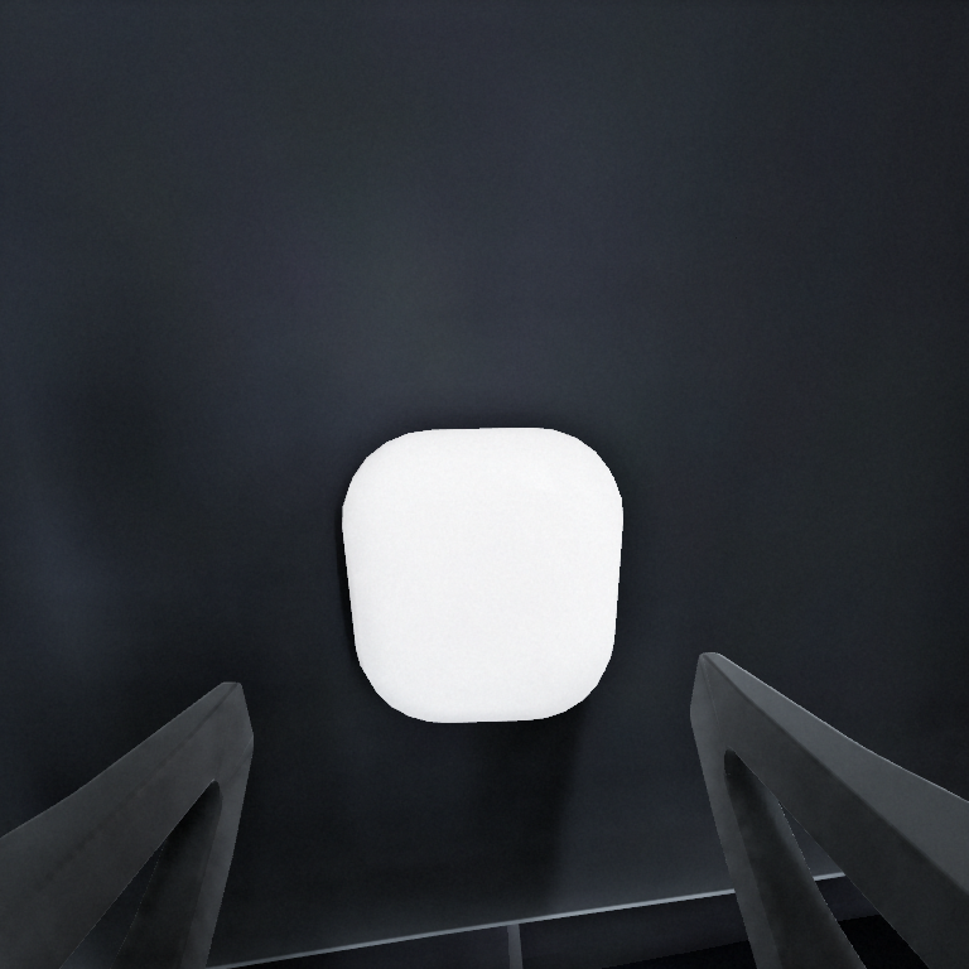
In the end effector's own frame, reaching the spot at (635, 271) takes a move of 3.0 cm right, 6.1 cm up and 3.9 cm forward.
Horizontally, the spot at (950, 671) is offset from the gripper to the right.
Only counting the approach direction, the small white case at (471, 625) is forward of the fingertip plane by 1.5 cm.
Distance from the fingertips to the spot at (97, 641): 8.9 cm.
Along where the gripper points, the separation between its tips and the spot at (950, 671) is 3.3 cm.
